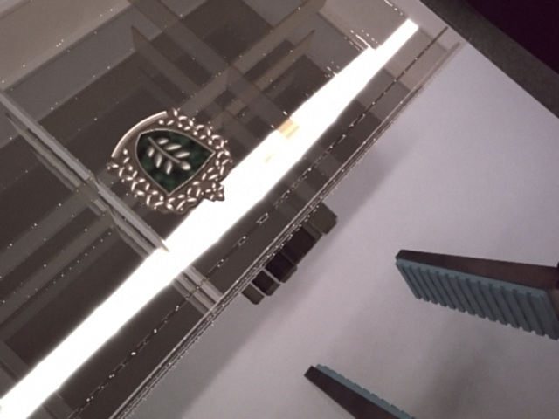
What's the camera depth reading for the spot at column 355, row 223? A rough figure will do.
about 11 in
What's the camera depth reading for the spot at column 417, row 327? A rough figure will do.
about 10 in
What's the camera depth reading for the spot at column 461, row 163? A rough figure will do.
about 12 in
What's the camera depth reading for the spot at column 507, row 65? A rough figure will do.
about 47 in
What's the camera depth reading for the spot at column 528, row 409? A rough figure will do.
about 10 in
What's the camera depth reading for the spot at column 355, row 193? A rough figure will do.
about 11 in
